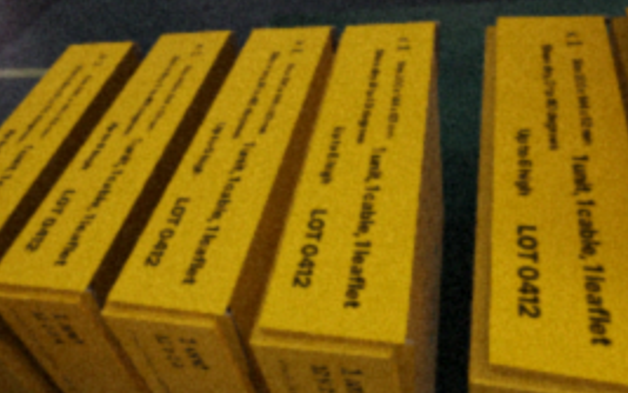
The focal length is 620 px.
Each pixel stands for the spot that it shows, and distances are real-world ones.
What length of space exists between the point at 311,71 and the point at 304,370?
0.161m

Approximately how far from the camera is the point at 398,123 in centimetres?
27.7

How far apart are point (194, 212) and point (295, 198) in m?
0.043

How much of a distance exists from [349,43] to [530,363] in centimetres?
19.8

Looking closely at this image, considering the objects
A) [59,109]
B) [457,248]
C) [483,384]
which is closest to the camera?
[483,384]

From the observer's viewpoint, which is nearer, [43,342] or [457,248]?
[43,342]

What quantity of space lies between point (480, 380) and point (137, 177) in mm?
171

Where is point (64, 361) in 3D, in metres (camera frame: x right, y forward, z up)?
(-0.114, 0.281, -0.075)

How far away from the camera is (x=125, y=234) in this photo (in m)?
0.265

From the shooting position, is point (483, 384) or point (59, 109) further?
point (59, 109)

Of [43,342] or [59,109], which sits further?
[59,109]

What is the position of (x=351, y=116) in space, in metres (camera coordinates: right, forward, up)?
(0.017, 0.285, 0.037)

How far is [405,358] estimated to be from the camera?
206 millimetres

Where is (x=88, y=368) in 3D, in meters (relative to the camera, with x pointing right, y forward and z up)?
(-0.103, 0.280, -0.077)

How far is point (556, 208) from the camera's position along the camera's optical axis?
0.226 meters

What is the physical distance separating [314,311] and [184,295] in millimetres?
50

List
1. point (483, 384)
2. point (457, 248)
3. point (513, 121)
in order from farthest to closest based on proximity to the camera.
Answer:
point (457, 248)
point (513, 121)
point (483, 384)

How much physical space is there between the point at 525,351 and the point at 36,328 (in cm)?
19.5

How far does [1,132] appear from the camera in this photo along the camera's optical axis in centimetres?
33.2

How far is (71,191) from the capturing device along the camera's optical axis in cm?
28.3

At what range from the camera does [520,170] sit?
0.791 ft

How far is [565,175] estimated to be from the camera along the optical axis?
23.7 cm

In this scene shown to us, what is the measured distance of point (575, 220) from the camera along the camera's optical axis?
0.726 ft
